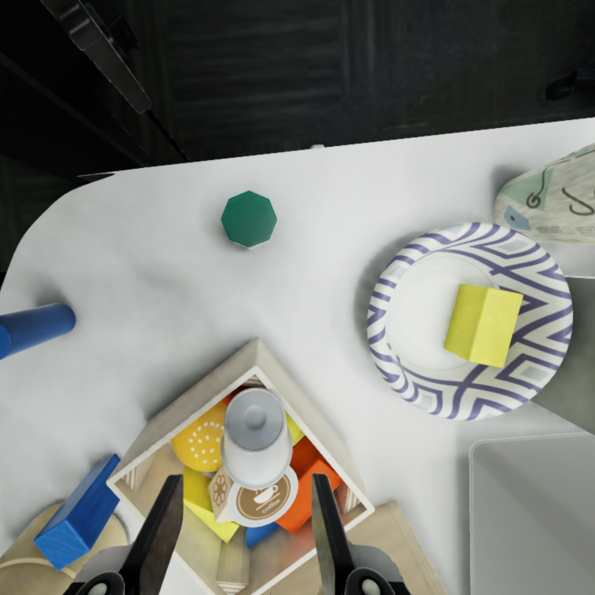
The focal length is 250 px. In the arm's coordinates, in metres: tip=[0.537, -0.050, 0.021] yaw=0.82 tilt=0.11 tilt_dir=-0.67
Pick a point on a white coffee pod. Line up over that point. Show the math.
White coffee pod: pixel (268, 439)
Where the gripper would land: (251, 434)
Error right in the picture ≈ 0.010 m
Error up in the picture ≈ -0.002 m
Picture right, in the arm's axes = (cos(yaw), sin(yaw)) = (cos(0.82), sin(0.82)) = (0.682, 0.731)
Picture up, in the arm's axes = (-sin(yaw), cos(yaw)) = (-0.731, 0.682)
Move = error right × picture right + error up × picture up = 0.010 × (0.682, 0.731) + (-0.002) × (-0.731, 0.682) = (0.008, 0.006) m
Target = tip + move = (0.537, -0.050) + (0.008, 0.006) = (0.545, -0.044) m
Length of the move = √(0.008² + 0.006²) = 0.010 m
Lined up before moving (within 0.02 m)? 0.010 < 0.02, so yes
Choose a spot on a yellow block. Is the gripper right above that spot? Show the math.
Yellow block: pixel (476, 330)
Where the gripper would land: (251, 434)
Error right in the picture ≈ 0.171 m
Error up in the picture ≈ 0.044 m
Picture right, in the arm's axes = (cos(yaw), sin(yaw)) = (cos(0.82), sin(0.82)) = (0.682, 0.731)
Picture up, in the arm's axes = (-sin(yaw), cos(yaw)) = (-0.731, 0.682)
Move = error right × picture right + error up × picture up = 0.171 × (0.682, 0.731) + 0.044 × (-0.731, 0.682) = (0.084, 0.155) m
Target = tip + move = (0.537, -0.050) + (0.084, 0.155) = (0.621, 0.105) m
Length of the move = √(0.084² + 0.155²) = 0.176 m
Lined up (within 0.02 m)? 0.176 ≥ 0.02, so no
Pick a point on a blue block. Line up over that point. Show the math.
Blue block: pixel (77, 523)
Where the gripper would land: (251, 434)
Error right in the picture ≈ -0.125 m
Error up in the picture ≈ -0.085 m
Picture right, in the arm's axes = (cos(yaw), sin(yaw)) = (cos(0.82), sin(0.82)) = (0.682, 0.731)
Picture up, in the arm's axes = (-sin(yaw), cos(yaw)) = (-0.731, 0.682)
Move = error right × picture right + error up × picture up = -0.125 × (0.682, 0.731) + (-0.085) × (-0.731, 0.682) = (-0.023, -0.149) m
Target = tip + move = (0.537, -0.050) + (-0.023, -0.149) = (0.514, -0.199) m
Length of the move = √((-0.023)² + (-0.149)²) = 0.151 m
Lined up before moving (within 0.02 m)? 0.151 ≥ 0.02, so no
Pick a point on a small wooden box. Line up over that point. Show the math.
Small wooden box: pixel (142, 463)
Where the gripper would land: (251, 434)
Error right in the picture ≈ -0.082 m
Error up in the picture ≈ -0.049 m
Picture right, in the arm's axes = (cos(yaw), sin(yaw)) = (cos(0.82), sin(0.82)) = (0.682, 0.731)
Picture up, in the arm's axes = (-sin(yaw), cos(yaw)) = (-0.731, 0.682)
Move = error right × picture right + error up × picture up = -0.082 × (0.682, 0.731) + (-0.049) × (-0.731, 0.682) = (-0.020, -0.093) m
Target = tip + move = (0.537, -0.050) + (-0.020, -0.093) = (0.517, -0.143) m
Length of the move = √((-0.020)² + (-0.093)²) = 0.095 m
Lined up before moving (within 0.02 m)? 0.095 ≥ 0.02, so no
